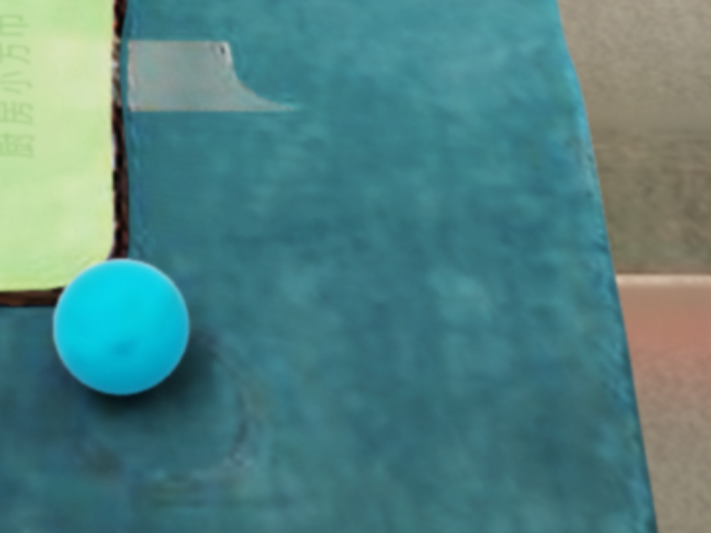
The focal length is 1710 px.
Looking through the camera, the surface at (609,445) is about 83.5 cm away.
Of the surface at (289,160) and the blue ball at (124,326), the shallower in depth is the blue ball at (124,326).
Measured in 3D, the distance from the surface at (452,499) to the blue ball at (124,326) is 17.4 cm.
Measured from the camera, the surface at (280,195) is 90.3 cm away.
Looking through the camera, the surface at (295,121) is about 93.4 cm away.
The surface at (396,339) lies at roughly 85.7 cm from the camera.
